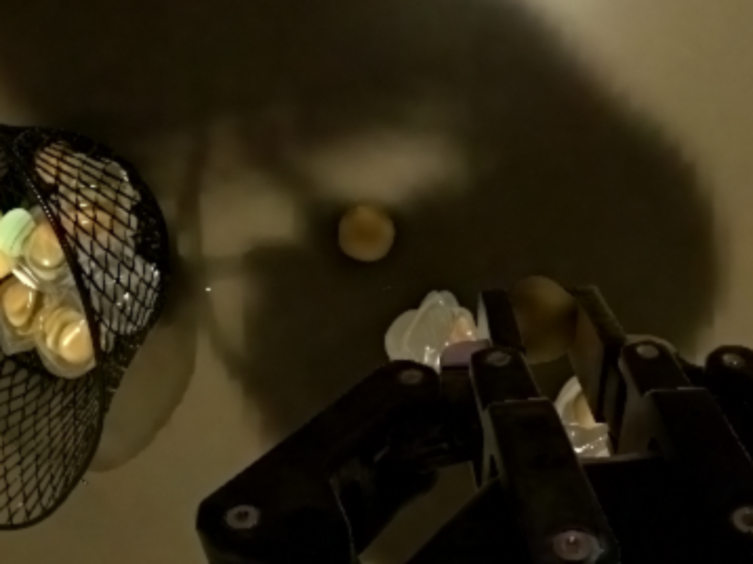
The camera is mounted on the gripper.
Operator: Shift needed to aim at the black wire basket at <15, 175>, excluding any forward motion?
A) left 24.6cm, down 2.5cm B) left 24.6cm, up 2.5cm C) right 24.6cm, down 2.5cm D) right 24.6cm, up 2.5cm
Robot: B) left 24.6cm, up 2.5cm
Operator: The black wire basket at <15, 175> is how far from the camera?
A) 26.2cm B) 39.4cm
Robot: A) 26.2cm
